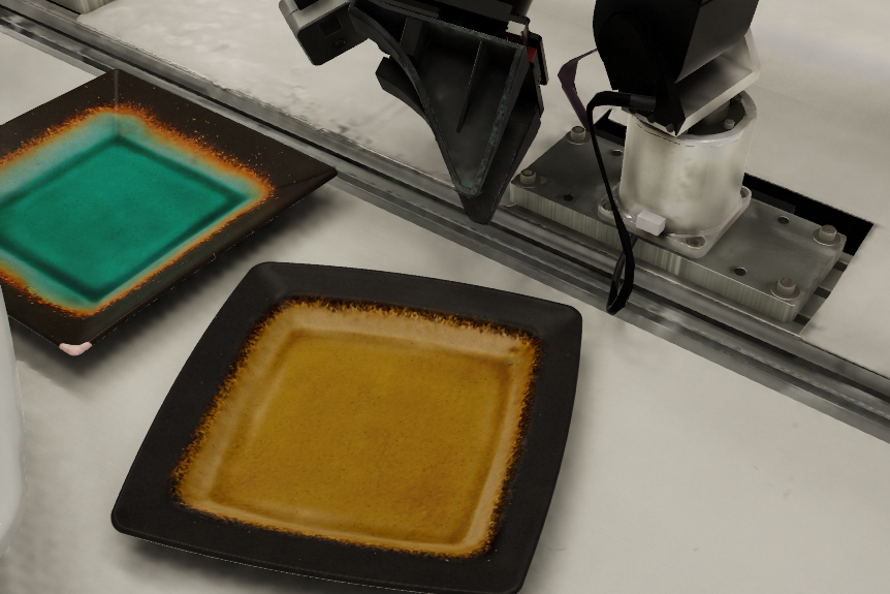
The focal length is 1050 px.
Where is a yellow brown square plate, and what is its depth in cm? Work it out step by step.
Location: (391, 446)
Edges: (169, 390), (562, 461)
Size in pixels = sqrt((562 - 169)^2 + (461 - 390)^2) = 399 px
Physical size: about 20.3 cm
Distance from the camera = focal length * physical size / size in pixels = 1050 * 20.3 / 399 = 53.4 cm
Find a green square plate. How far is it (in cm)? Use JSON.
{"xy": [130, 190], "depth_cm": 67.7}
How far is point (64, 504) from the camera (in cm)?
51.5
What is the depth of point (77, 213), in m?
0.659
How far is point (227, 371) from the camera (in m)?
0.551
